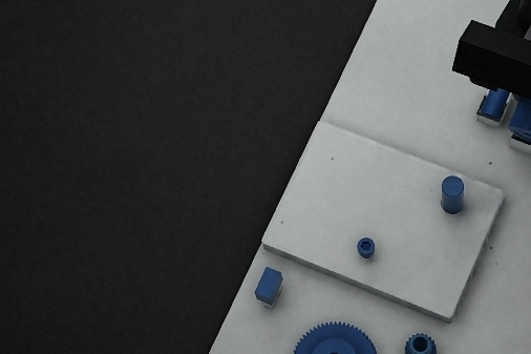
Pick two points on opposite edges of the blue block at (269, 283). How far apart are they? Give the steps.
True size ≈ 2.5 cm
Edge pixels: (262, 301), (275, 270)
Apparent size = √((275 − 262)² + (301 − 270)²) = 34 px
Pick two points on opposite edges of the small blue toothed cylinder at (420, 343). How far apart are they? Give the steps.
True size ≈ 2.0 cm
Edge pixels: (406, 343), (434, 343)
Apparent size = 434 − 406 = 28 px
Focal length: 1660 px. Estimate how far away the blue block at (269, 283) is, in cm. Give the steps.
Depth = focal length × true size / apparent size = 1660 × 2.5 / 34 = 122.1 cm
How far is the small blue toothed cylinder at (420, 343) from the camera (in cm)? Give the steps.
Depth = focal length × true size / apparent size = 1660 × 2.0 / 28 = 118.6 cm
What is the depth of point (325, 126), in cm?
125.3
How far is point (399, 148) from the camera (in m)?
1.26
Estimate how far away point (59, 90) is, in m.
1.30
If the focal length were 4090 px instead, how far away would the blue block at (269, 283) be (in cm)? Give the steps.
Depth = focal length × true size / apparent size = 4090 × 2.5 / 34 = 300.7 cm
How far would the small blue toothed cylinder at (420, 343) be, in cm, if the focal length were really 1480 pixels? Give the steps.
Depth = focal length × true size / apparent size = 1480 × 2.0 / 28 = 105.7 cm
